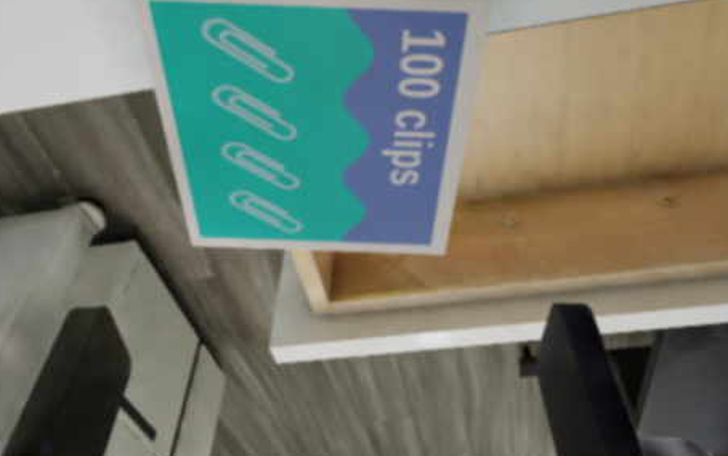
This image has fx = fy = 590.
Pick the farther one: the surface at (146,381) or the surface at (345,344).
The surface at (146,381)
The surface at (323,381) to the surface at (223,190), how far?
184.0 cm
Is the surface at (329,13) nearer than 5 cm to the camera or not?
No
How far into the scene is the surface at (323,381), counting from the camera?
191.6 cm
